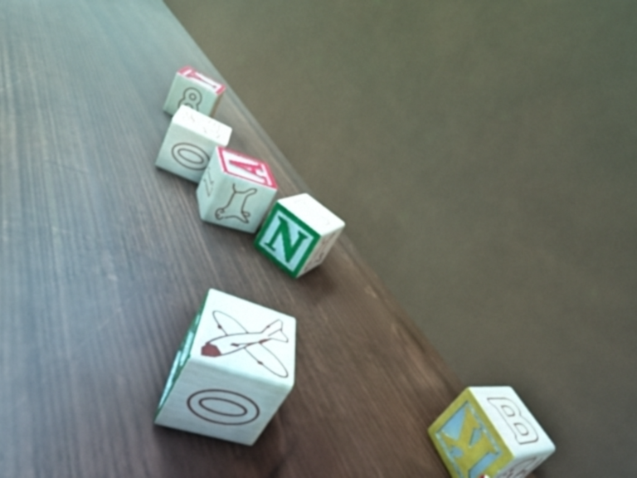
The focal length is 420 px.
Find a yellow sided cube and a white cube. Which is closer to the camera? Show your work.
Yellow sided cube: pixel (503, 444), depth ≈ 15.2 cm
White cube: pixel (231, 185), depth ≈ 21.0 cm
Compare the depths: 15.2 < 21.0
Answer: yellow sided cube
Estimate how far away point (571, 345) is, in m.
0.19
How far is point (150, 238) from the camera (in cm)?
18.4
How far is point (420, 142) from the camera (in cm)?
26.0
